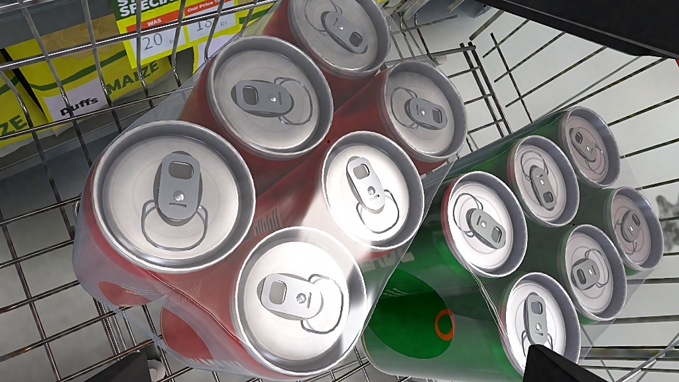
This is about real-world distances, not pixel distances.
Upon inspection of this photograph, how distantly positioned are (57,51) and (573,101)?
1.20 metres

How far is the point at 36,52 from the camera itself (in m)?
0.43

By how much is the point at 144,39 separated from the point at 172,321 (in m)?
0.25

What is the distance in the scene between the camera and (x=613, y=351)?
389 mm

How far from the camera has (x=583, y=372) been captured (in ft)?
0.30

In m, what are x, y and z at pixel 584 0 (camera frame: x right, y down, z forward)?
(0.061, -0.048, 0.117)

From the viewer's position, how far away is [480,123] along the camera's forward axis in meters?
1.06

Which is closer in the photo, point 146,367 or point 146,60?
point 146,367

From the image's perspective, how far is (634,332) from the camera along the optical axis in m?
1.08

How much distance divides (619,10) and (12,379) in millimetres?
823

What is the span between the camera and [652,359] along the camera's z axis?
1.161ft

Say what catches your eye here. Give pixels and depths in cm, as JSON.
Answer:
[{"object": "shopping cart", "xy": [148, 347], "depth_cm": 65.8}]

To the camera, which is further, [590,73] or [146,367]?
[590,73]

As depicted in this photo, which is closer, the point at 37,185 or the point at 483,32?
the point at 37,185

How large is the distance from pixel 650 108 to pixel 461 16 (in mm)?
813

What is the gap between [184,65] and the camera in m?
0.62

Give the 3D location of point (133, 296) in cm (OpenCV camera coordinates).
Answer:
(-9.1, 4.7, 20.6)

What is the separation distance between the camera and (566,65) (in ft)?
3.94
